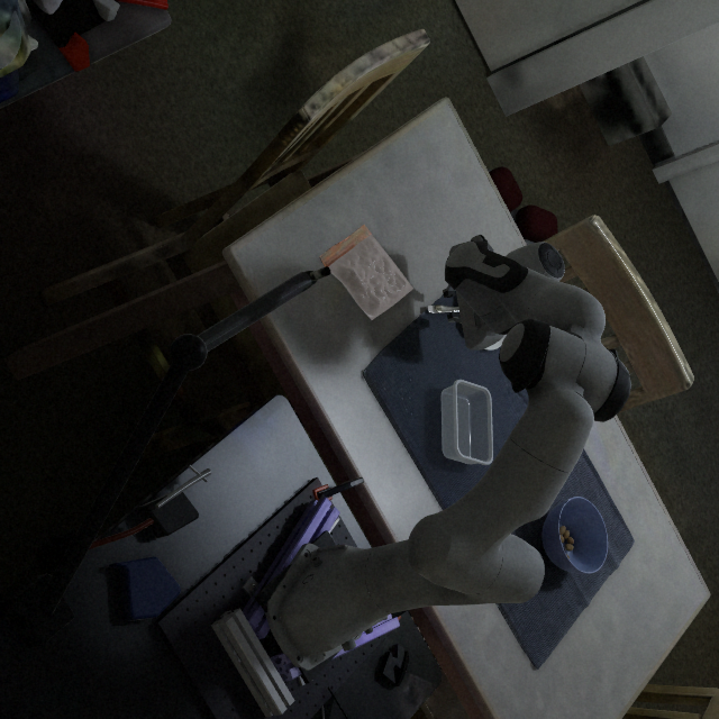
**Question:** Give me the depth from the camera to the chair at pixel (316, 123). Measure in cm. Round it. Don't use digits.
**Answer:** three hundred forty-three centimetres

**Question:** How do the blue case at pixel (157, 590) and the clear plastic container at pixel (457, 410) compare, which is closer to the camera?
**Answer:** the blue case

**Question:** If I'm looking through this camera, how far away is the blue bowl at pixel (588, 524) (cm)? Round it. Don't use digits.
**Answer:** three hundred fifty-two centimetres

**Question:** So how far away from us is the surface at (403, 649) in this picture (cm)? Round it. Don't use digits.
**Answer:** three hundred fifteen centimetres

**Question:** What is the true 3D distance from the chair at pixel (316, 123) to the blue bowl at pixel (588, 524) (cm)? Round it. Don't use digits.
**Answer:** ninety-five centimetres

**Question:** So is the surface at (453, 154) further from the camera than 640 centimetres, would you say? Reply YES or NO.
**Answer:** NO

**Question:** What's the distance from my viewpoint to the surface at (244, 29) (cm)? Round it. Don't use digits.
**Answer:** four hundred thirty-four centimetres

